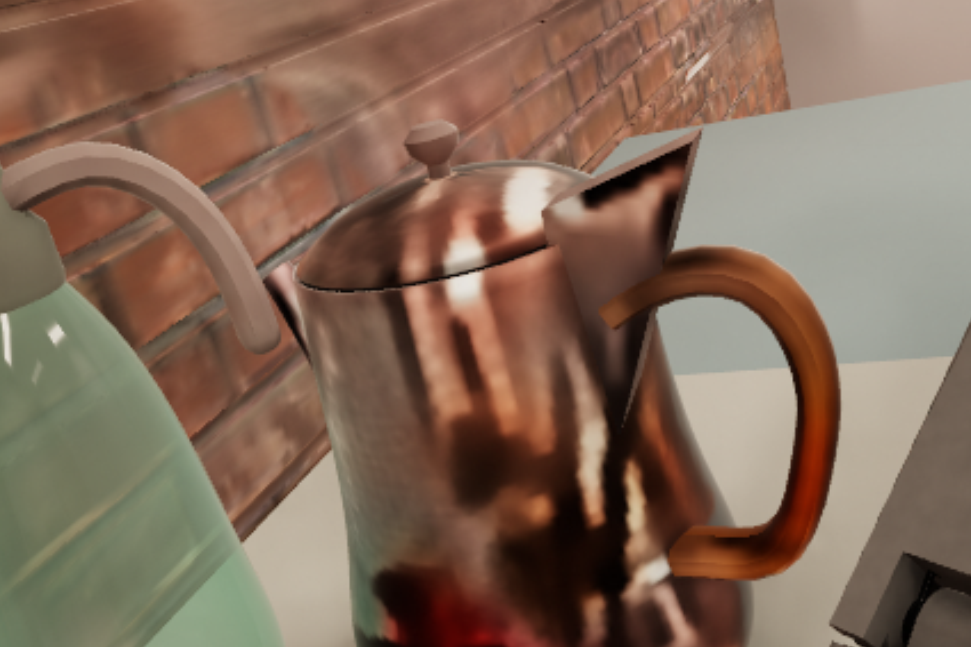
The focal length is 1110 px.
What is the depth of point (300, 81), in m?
0.75
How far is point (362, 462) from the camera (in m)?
0.38
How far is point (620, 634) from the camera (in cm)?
37.3
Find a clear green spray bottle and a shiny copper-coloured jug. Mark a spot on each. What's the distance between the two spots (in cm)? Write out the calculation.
Clear green spray bottle: at (99, 542), depth ~ 38.4 cm
Shiny copper-coloured jug: at (453, 392), depth ~ 35.4 cm
Difference across the image ~ 13.4 cm
Depth difference = 38.4 - 35.4 = 3.0 cm
Distance = sqrt(difference across the image**2 + depth difference**2) = sqrt(13.4**2 + 3.0**2) = 13.7 cm
